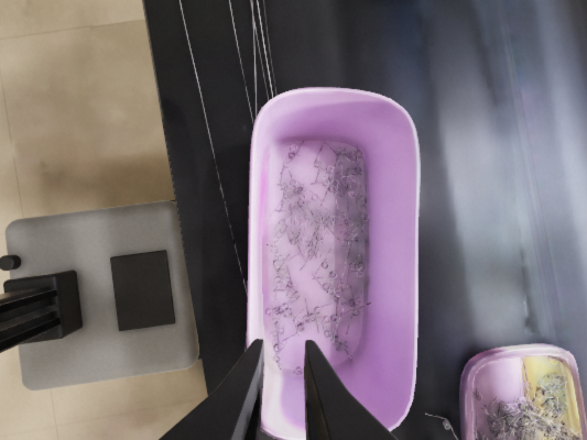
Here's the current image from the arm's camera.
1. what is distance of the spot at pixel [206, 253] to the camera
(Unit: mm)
Approx. 180 mm
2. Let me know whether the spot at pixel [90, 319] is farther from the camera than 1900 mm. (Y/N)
N
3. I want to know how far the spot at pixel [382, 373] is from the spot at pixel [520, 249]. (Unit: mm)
Approx. 113 mm
